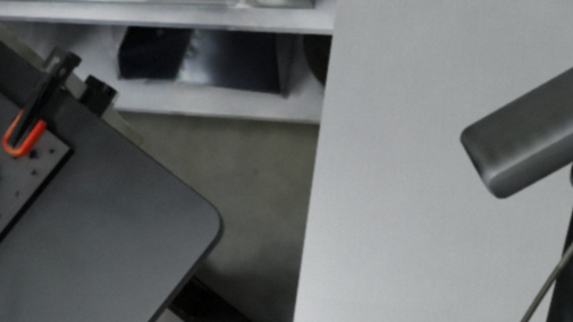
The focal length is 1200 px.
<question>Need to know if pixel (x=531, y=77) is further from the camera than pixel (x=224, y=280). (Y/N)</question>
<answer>N</answer>
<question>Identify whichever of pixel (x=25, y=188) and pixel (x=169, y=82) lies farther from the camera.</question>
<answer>pixel (x=169, y=82)</answer>
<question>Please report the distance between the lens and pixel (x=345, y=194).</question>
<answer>around 1.06 m</answer>
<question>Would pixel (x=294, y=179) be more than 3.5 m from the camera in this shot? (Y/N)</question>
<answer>N</answer>
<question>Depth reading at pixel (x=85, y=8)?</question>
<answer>around 1.65 m</answer>
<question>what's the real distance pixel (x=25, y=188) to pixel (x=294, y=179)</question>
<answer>around 1.02 m</answer>
